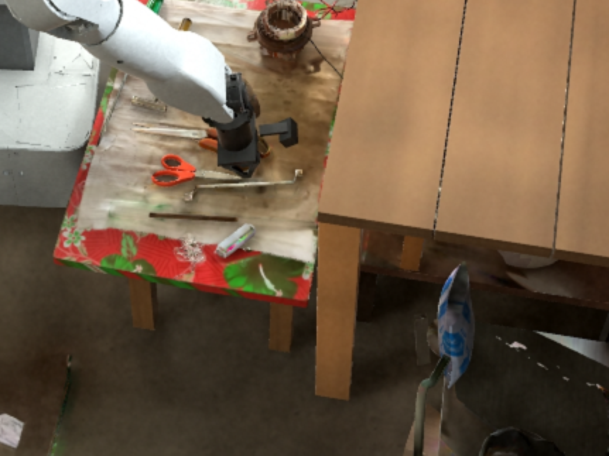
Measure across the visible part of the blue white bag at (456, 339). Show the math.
Actual size ≈ 18.9 cm
Endpoints: (456, 268), (456, 379)
Size in the image = 379 - 268 = 111 px
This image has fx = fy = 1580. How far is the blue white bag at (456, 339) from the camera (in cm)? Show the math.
Distance = focal length · actual size / size in the image = 1580 · 18.9 / 111 = 269.0 cm
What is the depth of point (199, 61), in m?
2.457
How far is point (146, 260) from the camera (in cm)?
270.0
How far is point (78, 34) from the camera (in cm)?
230.0
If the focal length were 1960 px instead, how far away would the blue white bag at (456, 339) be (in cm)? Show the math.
Distance = focal length · actual size / size in the image = 1960 · 18.9 / 111 = 333.7 cm
